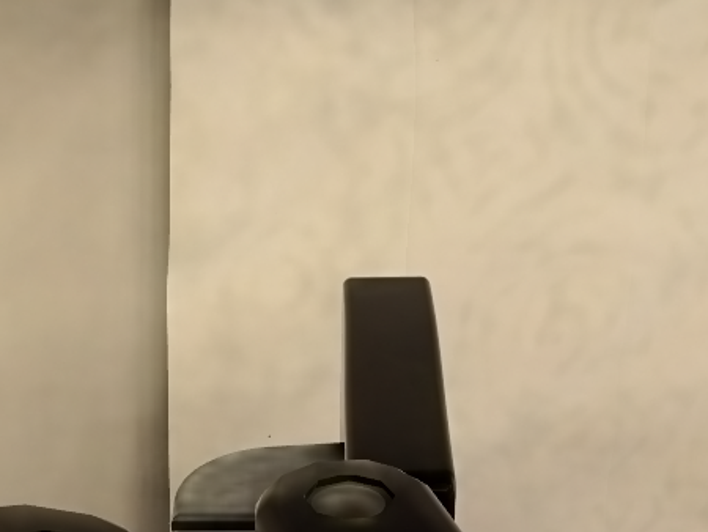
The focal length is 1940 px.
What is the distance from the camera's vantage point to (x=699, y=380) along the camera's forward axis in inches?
11.16

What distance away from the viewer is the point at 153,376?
23.5 centimetres

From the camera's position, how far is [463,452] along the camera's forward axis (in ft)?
0.863

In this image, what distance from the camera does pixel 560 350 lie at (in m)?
0.267

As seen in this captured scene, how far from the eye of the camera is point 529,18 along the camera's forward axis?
24.6cm

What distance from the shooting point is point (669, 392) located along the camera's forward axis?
11.06 inches

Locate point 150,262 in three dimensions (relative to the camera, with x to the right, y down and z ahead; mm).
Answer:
(-24, 0, 230)

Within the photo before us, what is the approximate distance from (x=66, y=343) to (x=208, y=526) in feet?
0.330

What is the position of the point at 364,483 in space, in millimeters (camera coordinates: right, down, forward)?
(1, 14, 123)

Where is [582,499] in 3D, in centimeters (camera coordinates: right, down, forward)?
(3.3, 3.4, 27.9)

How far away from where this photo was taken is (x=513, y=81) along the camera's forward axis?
0.811 ft

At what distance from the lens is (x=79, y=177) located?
0.221m

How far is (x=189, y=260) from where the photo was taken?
0.229 meters
